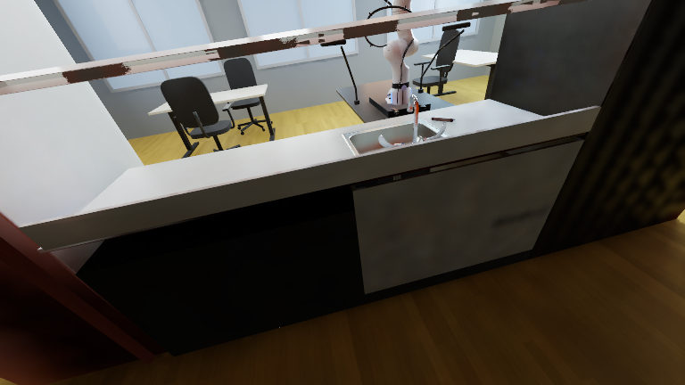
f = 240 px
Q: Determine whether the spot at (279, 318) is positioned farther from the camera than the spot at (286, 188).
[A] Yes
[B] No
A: [A] Yes
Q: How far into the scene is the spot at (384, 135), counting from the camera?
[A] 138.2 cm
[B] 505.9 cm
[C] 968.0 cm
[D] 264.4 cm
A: [A] 138.2 cm
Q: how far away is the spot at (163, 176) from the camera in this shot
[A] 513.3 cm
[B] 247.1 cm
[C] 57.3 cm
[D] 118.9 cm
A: [D] 118.9 cm
